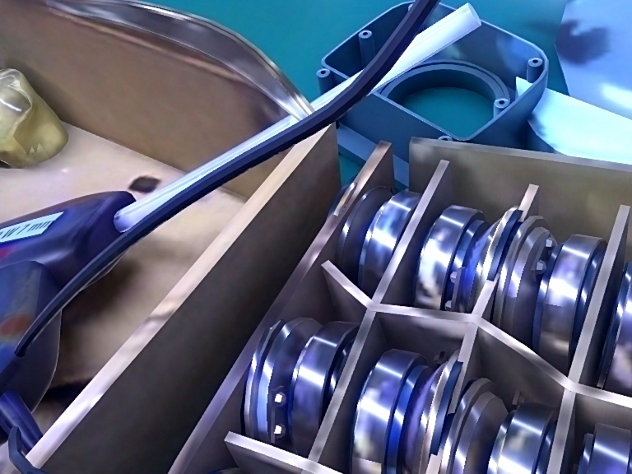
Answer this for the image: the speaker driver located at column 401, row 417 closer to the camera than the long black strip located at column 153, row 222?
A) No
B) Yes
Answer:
A) No
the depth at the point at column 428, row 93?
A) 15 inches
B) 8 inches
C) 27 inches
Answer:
A) 15 inches
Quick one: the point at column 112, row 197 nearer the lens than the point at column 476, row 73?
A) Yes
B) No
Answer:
A) Yes
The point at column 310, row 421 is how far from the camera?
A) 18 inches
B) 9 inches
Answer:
B) 9 inches
